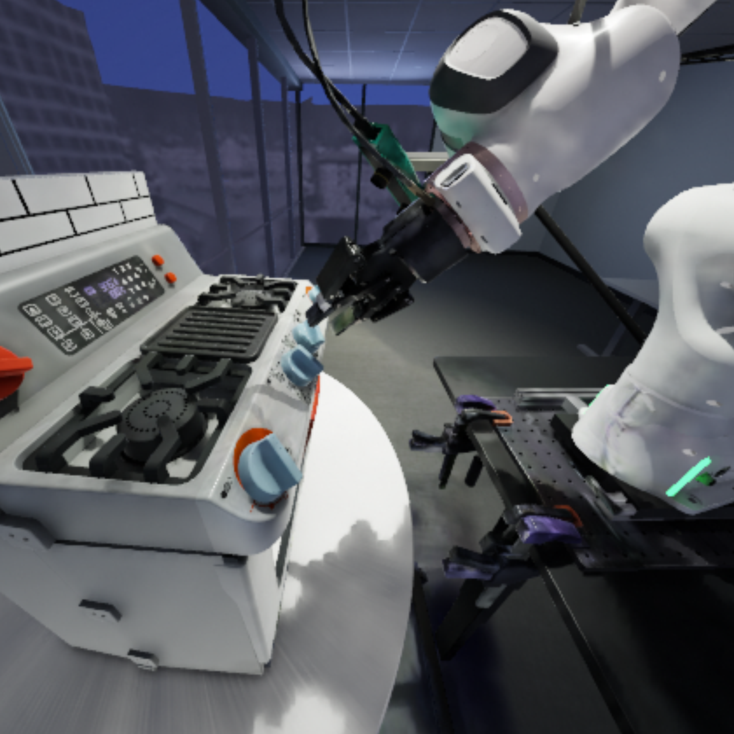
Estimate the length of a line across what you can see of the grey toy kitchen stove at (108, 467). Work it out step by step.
Actual size ≈ 55.7 cm
Edges: (108, 171), (108, 653)
Size in the image = 653 − 171 = 482 px
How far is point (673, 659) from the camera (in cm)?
31.3
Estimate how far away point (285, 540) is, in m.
0.41
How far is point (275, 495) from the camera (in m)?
0.20
